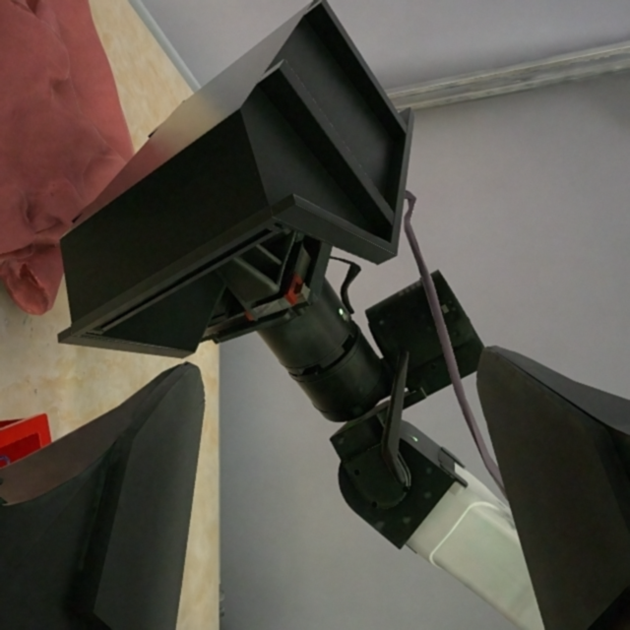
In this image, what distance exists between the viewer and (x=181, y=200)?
0.680 feet

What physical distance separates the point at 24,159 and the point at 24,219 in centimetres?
5.4

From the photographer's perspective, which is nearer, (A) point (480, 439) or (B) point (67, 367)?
(A) point (480, 439)

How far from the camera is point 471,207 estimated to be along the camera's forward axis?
2.761 feet

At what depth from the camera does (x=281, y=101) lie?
0.216 m

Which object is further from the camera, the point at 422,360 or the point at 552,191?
the point at 552,191

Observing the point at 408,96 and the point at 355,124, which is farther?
the point at 408,96

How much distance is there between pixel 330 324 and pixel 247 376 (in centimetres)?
49.9

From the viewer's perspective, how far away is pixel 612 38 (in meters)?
0.814

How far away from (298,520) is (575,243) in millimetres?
511

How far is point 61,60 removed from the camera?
437 millimetres

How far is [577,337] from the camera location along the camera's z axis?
0.763 meters

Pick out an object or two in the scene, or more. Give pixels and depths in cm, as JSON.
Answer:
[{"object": "black plastic bin", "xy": [277, 115], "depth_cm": 21.5}]

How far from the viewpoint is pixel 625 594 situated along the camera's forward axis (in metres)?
0.086

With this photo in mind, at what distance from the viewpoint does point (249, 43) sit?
31.04 inches

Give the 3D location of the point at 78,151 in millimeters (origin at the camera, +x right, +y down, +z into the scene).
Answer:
(-178, -123, 457)

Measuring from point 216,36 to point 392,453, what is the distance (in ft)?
2.039

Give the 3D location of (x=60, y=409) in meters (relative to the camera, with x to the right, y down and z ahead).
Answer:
(-0.198, 0.073, 0.473)
